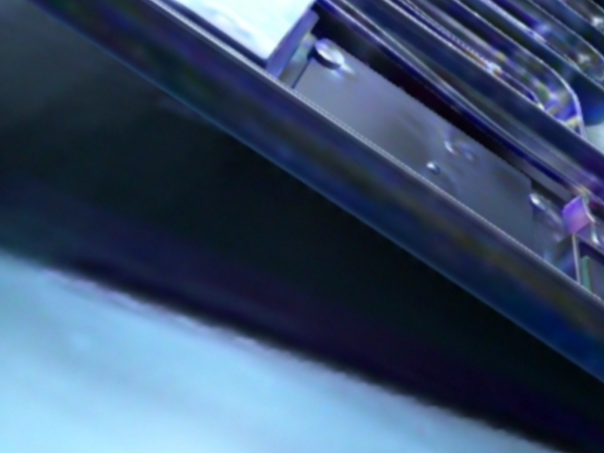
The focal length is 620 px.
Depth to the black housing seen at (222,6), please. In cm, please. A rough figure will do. 13 centimeters.
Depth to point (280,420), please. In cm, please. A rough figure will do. 12 centimeters.
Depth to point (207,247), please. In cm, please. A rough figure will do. 15 centimeters.
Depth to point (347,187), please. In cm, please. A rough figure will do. 12 centimeters.
